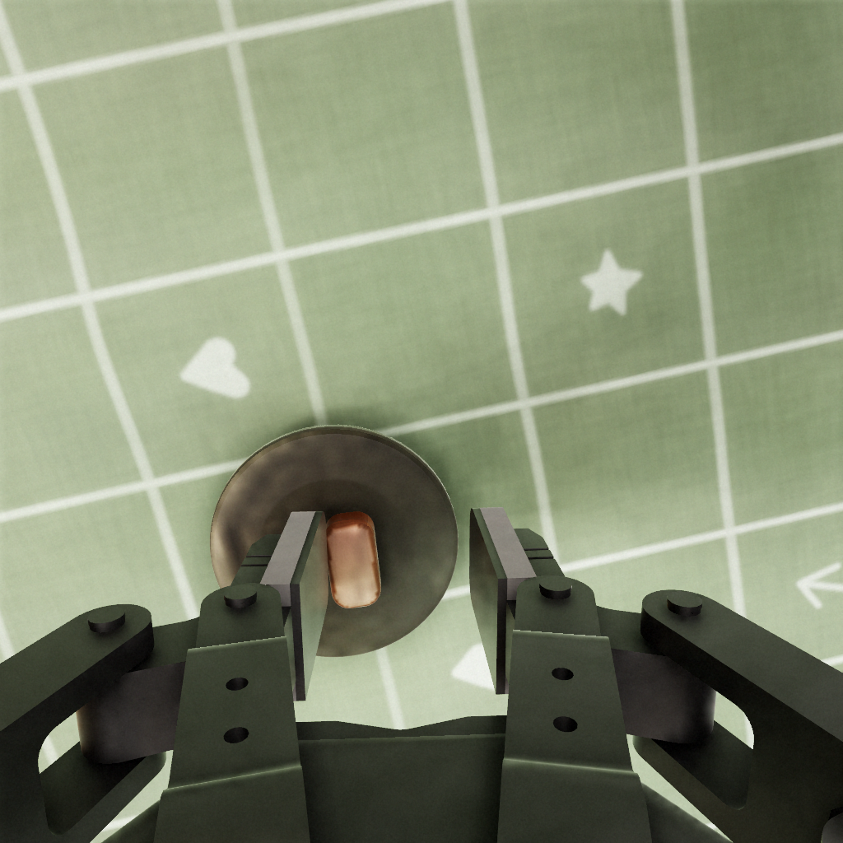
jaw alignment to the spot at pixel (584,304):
4.6 centimetres to the right and 5.1 centimetres up
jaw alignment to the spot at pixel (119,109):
6.1 centimetres to the left and 9.5 centimetres up
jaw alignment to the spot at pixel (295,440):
2.3 centimetres to the left and 2.2 centimetres up
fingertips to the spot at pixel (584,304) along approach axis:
3.5 centimetres
